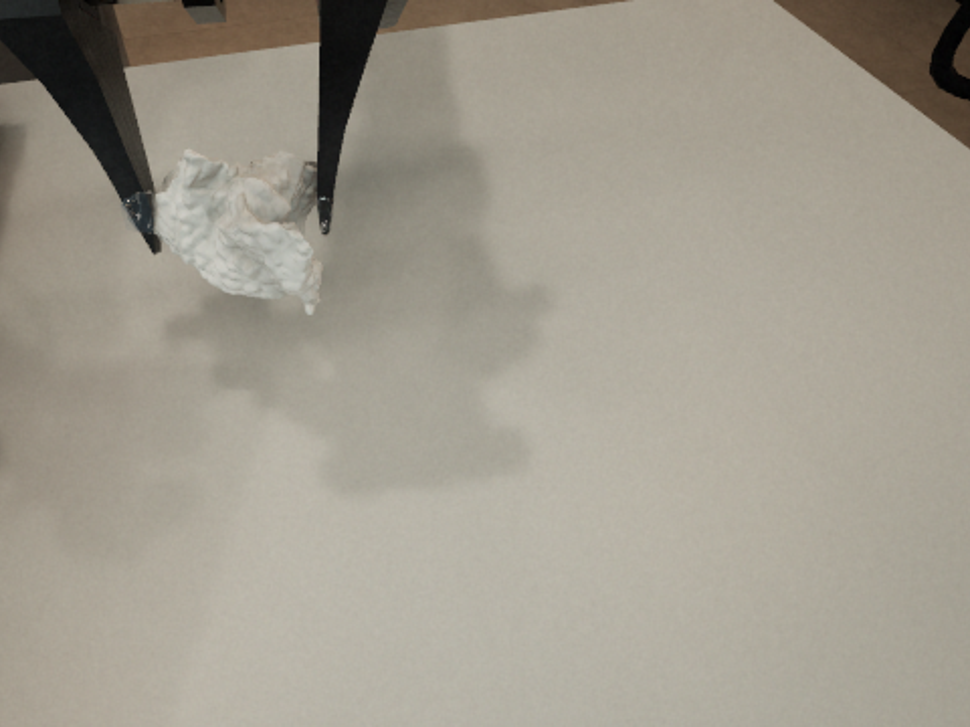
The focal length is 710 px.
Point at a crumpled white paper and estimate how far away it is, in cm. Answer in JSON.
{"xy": [233, 249], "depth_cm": 23.7}
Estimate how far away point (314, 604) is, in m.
0.265
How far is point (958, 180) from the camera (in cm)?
45.7
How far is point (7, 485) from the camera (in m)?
0.286
